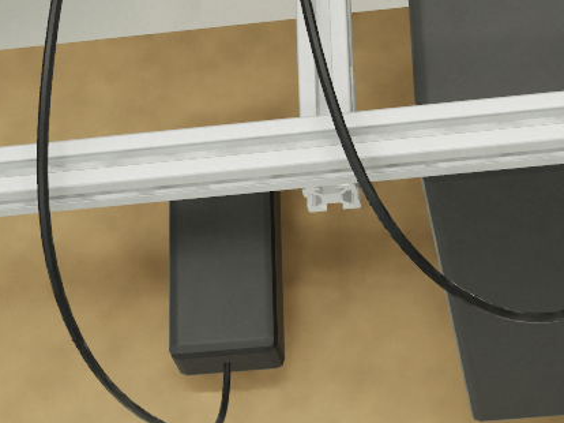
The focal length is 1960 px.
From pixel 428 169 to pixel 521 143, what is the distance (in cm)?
3.7

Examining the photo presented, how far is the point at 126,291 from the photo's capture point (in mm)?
1128

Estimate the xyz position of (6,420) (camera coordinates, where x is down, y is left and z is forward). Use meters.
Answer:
(0.117, 0.155, 1.105)

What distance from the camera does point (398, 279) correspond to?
1.104 meters

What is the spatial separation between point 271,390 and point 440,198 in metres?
0.304

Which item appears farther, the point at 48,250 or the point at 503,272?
the point at 503,272

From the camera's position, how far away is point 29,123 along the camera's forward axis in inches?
46.73

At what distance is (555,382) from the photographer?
100.5 centimetres

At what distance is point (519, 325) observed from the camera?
0.935 metres

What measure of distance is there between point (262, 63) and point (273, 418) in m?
0.225

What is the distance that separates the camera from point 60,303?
2.393 ft

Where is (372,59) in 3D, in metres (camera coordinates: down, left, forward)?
(-0.090, -0.054, 1.169)

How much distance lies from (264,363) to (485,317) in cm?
18.9

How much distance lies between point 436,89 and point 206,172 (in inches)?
5.21

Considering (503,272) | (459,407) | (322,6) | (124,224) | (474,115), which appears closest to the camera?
(474,115)

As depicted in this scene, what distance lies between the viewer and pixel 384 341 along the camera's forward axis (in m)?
1.089

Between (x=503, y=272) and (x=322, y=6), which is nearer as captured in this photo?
(x=322, y=6)

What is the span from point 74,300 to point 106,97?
133 millimetres

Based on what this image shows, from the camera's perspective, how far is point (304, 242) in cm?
112.4

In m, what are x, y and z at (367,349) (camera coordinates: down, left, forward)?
(0.076, -0.047, 1.089)

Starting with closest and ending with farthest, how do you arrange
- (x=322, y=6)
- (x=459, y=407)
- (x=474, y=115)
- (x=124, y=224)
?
1. (x=474, y=115)
2. (x=322, y=6)
3. (x=459, y=407)
4. (x=124, y=224)

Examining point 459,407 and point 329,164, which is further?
point 459,407

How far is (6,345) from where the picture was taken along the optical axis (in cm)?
112.5
